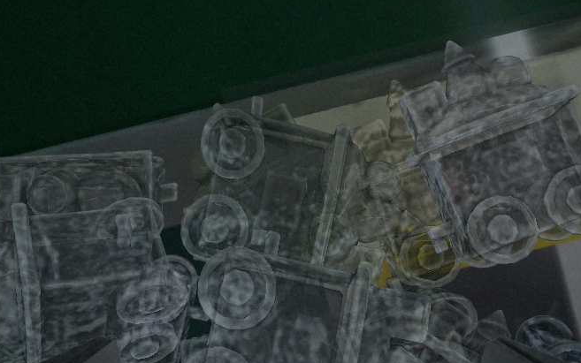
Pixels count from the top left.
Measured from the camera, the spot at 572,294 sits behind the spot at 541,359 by 199 mm.
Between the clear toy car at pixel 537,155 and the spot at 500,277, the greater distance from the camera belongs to the spot at 500,277.
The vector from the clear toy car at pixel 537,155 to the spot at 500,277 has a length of 76 mm.
